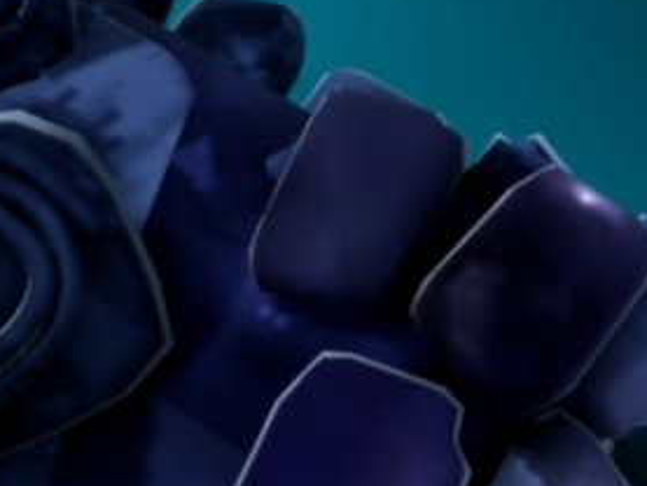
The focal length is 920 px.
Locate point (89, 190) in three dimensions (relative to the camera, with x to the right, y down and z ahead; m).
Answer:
(-0.062, -0.014, 0.261)

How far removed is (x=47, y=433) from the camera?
245 millimetres

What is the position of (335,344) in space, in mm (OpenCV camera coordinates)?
(4, 29, 268)

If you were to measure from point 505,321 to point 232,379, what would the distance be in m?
0.08

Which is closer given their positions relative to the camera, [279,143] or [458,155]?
[458,155]

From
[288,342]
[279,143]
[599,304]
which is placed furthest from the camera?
[279,143]

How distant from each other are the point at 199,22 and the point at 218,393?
0.14 meters

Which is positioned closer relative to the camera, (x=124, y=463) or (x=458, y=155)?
(x=124, y=463)

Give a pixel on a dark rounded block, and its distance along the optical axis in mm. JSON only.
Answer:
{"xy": [533, 325], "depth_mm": 237}

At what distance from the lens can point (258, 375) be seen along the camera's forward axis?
0.865 feet

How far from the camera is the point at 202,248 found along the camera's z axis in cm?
28.3

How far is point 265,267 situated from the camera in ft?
0.87

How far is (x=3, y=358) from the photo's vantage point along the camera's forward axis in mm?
230

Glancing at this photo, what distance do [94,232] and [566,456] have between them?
0.465 feet

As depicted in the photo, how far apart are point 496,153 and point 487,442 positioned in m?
0.10

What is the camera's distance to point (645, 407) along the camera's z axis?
0.874 ft

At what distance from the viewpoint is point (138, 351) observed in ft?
0.84

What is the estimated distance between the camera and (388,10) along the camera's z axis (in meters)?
0.49
